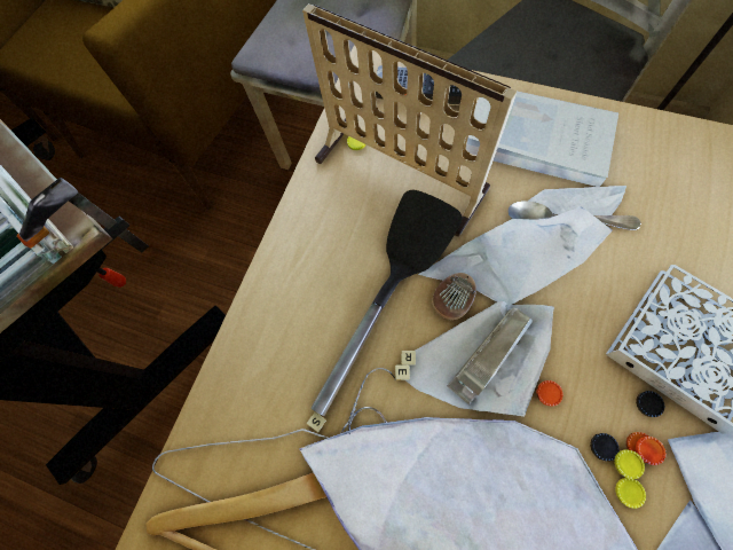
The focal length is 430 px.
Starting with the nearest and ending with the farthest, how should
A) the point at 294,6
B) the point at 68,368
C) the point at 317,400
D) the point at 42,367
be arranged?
the point at 317,400
the point at 42,367
the point at 68,368
the point at 294,6

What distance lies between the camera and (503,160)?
0.68m

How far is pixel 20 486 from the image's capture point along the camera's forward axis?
4.154 ft

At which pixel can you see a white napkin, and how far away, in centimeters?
[564, 241], 56.8 centimeters

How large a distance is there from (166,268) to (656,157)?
4.657ft

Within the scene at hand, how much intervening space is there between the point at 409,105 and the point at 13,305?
0.66 m

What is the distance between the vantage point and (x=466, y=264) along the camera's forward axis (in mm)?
620

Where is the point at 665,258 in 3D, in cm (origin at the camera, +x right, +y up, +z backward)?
(42.9, 2.4, -61.0)

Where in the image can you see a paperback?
(546, 138)

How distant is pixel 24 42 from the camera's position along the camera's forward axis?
127.5 centimetres

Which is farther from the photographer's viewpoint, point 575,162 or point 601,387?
point 575,162

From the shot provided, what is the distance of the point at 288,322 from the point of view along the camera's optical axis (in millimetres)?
615

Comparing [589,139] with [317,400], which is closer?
[317,400]

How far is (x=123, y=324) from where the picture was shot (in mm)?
1422

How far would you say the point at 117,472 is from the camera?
4.138 ft

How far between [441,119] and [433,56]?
0.08 meters

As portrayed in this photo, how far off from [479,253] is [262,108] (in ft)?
3.14

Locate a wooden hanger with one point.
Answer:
(293, 494)

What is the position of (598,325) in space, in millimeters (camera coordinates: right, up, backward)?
(317, -70, -584)

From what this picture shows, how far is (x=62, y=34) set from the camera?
1270 mm

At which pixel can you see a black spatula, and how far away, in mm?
[410,251], 624 mm

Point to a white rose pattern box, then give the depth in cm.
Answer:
(664, 380), 51.7 cm
